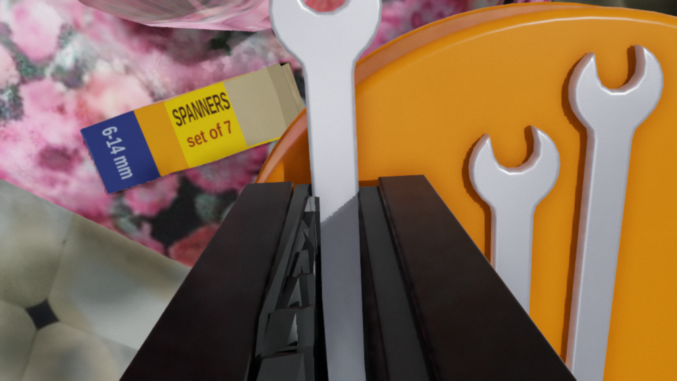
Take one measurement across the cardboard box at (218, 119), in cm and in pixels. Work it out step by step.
True size ~ 11.2 cm
Endpoints: (93, 160), (300, 94)
Size in pixels = sqrt((300 - 93)**2 + (160 - 94)**2) = 217 px
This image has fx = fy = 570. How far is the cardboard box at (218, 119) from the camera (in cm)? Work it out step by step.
Depth = focal length * true size / size in pixels = 570 * 11.2 / 217 = 29.4 cm
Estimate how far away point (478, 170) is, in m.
0.082
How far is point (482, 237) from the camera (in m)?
0.088
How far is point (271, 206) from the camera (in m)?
0.067
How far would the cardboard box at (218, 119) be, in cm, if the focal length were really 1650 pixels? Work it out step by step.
Depth = focal length * true size / size in pixels = 1650 * 11.2 / 217 = 85.2 cm
